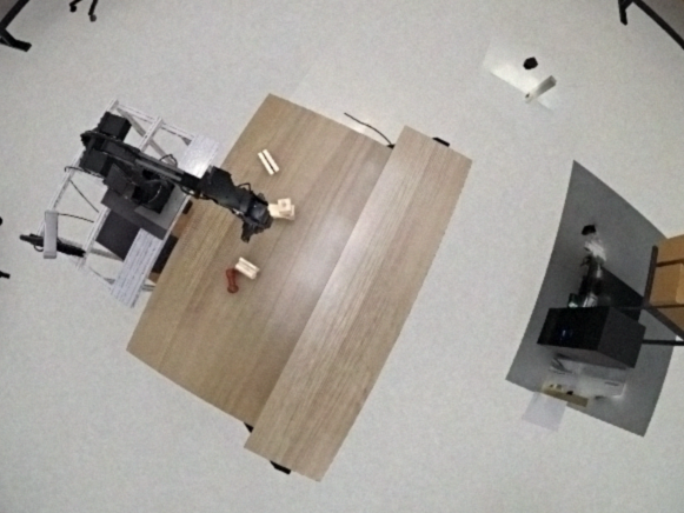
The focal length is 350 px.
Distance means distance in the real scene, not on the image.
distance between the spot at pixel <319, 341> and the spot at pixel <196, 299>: 13.5 inches
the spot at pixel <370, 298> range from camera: 27.9 inches
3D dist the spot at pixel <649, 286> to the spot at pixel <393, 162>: 52.5 inches
